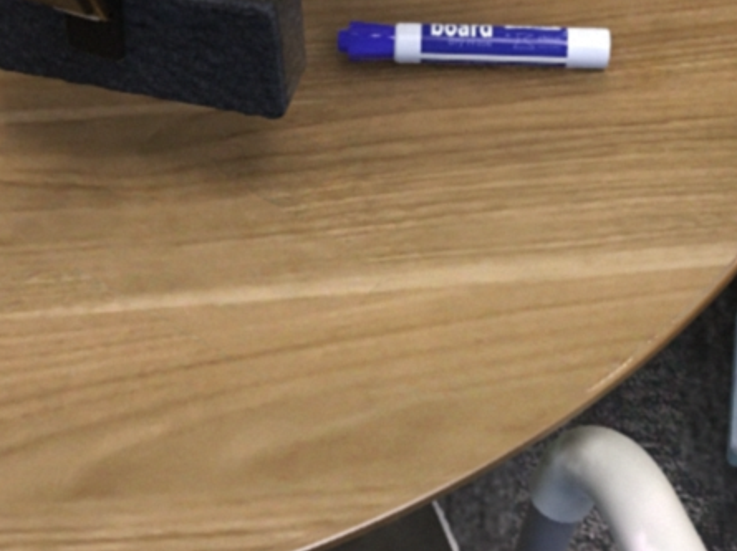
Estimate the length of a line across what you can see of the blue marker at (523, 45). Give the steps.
Actual size ≈ 9.5 cm
Opposite edges: (394, 42), (609, 48)
Size in pixels = √((609 − 394)² + (48 − 42)²) = 215 px
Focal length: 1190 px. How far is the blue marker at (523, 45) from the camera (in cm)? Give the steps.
Depth = focal length × actual size ÷ size in pixels = 1190 × 9.5 ÷ 215 = 52.6 cm
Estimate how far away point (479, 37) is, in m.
0.526
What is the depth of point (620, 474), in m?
0.442
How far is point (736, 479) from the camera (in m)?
1.195
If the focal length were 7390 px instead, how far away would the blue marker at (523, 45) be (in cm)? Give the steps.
Depth = focal length × actual size ÷ size in pixels = 7390 × 9.5 ÷ 215 = 326.5 cm
